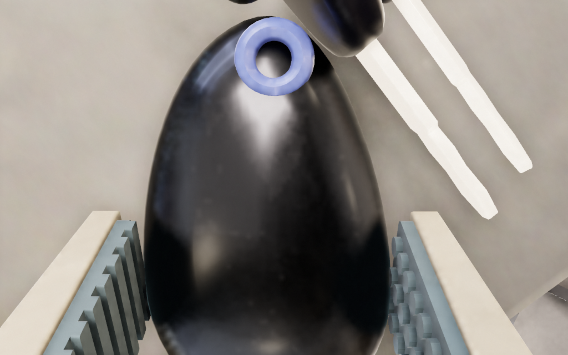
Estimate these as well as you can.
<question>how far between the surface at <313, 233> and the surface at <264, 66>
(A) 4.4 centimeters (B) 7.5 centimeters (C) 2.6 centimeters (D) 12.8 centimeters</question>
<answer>(C)</answer>
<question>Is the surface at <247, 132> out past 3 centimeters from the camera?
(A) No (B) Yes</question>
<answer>(B)</answer>
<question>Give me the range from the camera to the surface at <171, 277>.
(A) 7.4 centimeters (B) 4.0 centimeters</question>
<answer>(A)</answer>
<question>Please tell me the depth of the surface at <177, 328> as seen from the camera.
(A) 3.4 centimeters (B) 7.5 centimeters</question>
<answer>(B)</answer>
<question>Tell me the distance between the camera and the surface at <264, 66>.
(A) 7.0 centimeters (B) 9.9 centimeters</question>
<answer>(A)</answer>
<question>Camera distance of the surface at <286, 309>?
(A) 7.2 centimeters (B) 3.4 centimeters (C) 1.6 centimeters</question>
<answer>(A)</answer>
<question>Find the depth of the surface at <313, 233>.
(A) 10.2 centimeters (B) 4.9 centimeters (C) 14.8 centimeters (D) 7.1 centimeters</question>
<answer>(D)</answer>
